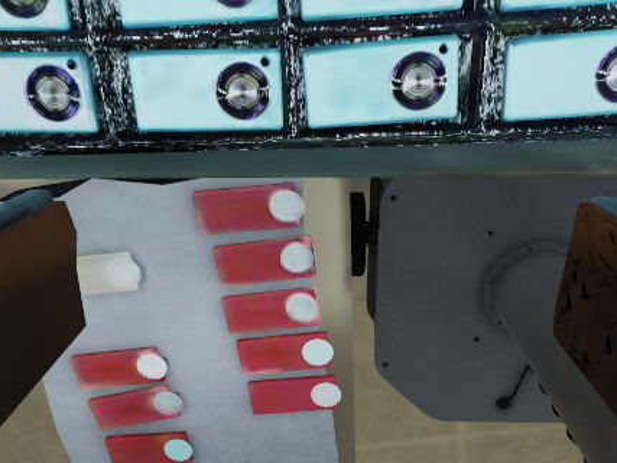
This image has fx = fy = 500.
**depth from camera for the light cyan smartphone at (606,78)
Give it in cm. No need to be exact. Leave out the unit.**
34

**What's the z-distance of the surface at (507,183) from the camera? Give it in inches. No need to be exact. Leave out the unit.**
33

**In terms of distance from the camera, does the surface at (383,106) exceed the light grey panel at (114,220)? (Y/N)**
N.

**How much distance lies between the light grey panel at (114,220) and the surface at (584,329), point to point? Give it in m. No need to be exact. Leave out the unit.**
0.63

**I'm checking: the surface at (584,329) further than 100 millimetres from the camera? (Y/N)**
N.

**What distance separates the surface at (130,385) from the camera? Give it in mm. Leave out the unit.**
730

